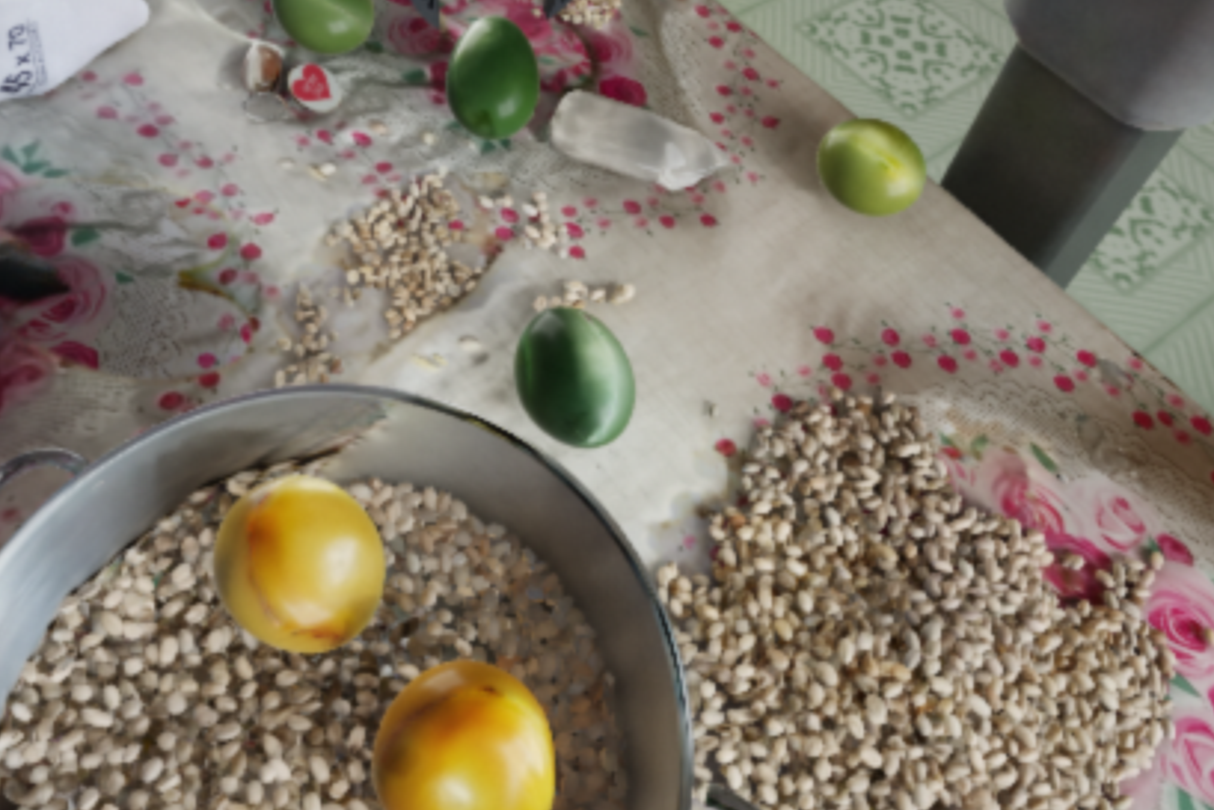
the yellow oval fruit located at (313, 559) distance from lens (inches) = 18.1
breadth of the yellow oval fruit located at (313, 559) (inches) = 2.8
